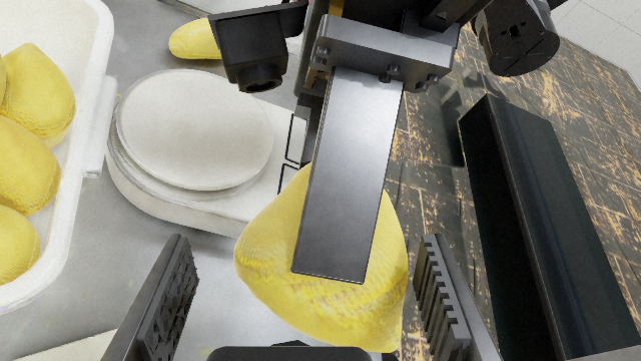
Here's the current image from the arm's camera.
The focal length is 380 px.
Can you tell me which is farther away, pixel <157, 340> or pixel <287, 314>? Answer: Pixel <287, 314>.
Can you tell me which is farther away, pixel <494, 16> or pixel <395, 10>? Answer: Pixel <494, 16>.
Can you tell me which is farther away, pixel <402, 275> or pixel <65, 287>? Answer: Pixel <65, 287>.
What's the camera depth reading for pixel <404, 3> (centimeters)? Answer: 10.2 centimetres.
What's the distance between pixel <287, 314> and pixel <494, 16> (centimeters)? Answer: 37.6 centimetres.
